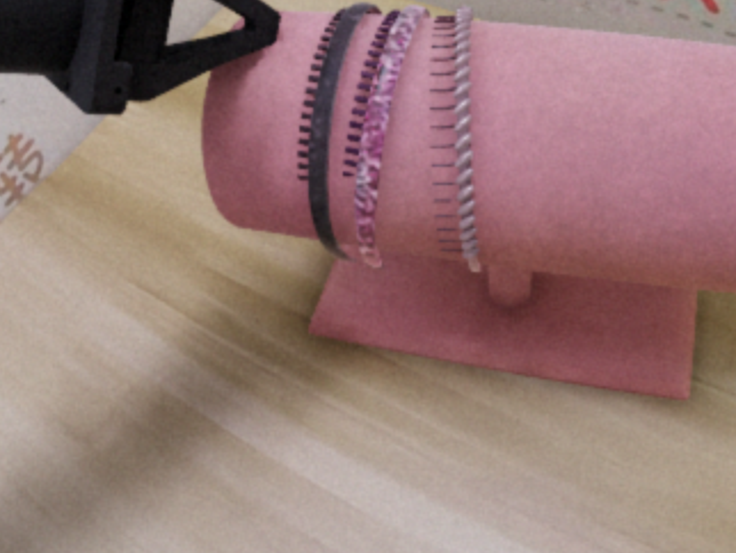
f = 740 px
> So how far away from us is the mottled pink headband located at x=378, y=117 in this picture? Report lengths in m.
0.297 metres
> Which object lies further away from the lens, the pink headband display stand located at x=595, y=179 or the spot at pixel x=387, y=291?
the spot at pixel x=387, y=291
> Estimate depth: the black toothed headband located at x=323, y=117. Report lengths in m.
0.304 metres
